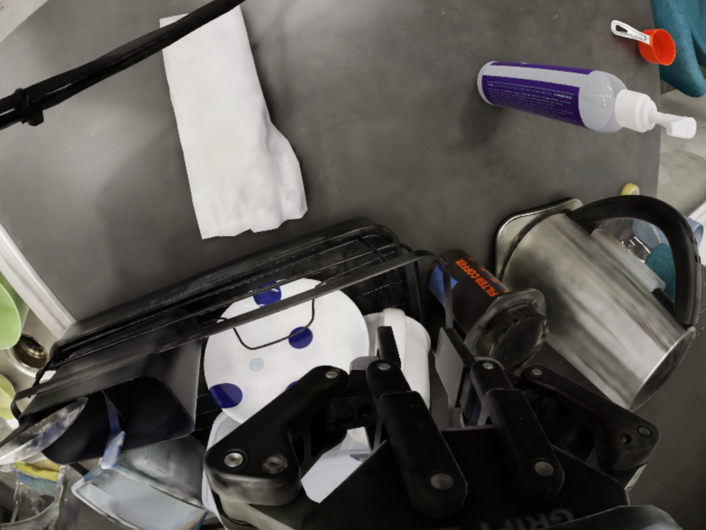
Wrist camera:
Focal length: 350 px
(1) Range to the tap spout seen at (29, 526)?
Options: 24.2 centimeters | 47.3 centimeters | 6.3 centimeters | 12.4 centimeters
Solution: 24.2 centimeters
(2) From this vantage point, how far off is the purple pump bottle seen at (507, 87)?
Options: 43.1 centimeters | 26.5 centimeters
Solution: 26.5 centimeters
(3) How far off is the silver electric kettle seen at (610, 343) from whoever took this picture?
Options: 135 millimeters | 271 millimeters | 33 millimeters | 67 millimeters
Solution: 271 millimeters
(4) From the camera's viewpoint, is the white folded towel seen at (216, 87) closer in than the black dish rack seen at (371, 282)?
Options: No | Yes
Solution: Yes
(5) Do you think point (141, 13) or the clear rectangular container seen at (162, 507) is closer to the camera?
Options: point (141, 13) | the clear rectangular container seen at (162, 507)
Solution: point (141, 13)
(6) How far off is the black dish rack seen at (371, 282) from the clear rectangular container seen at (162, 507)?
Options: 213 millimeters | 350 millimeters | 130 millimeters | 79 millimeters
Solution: 350 millimeters
